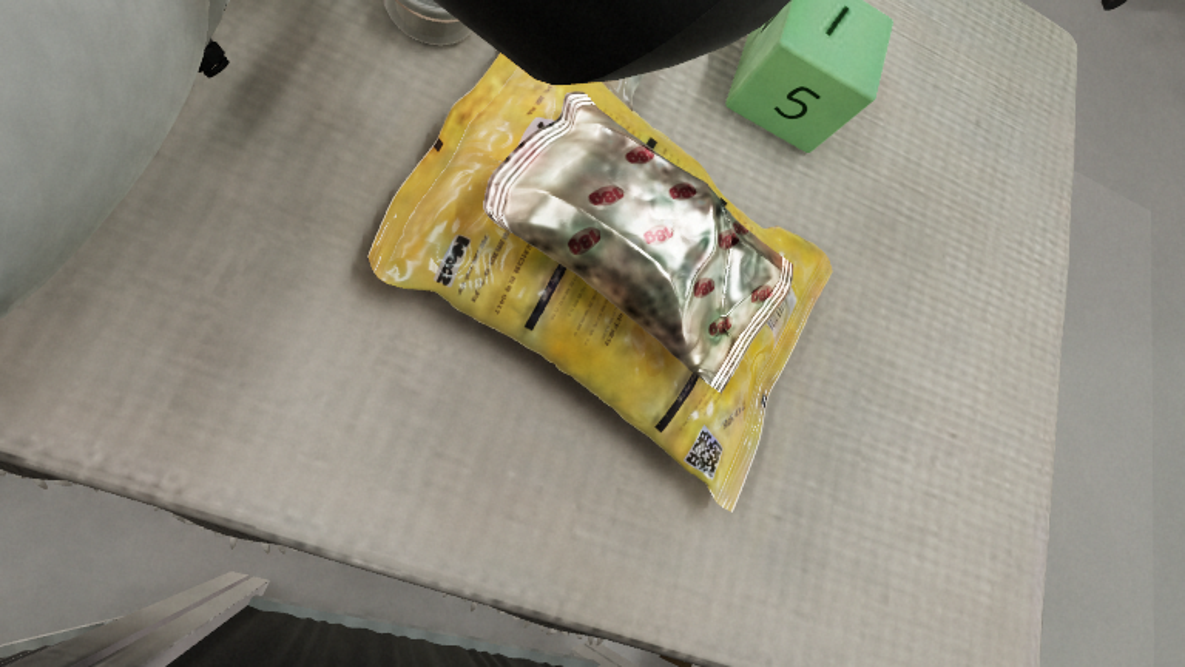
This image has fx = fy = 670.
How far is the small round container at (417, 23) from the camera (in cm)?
37.8
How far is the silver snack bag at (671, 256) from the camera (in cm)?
34.3
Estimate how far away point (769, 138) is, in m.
0.467
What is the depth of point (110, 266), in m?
0.321
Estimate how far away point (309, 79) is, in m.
0.375
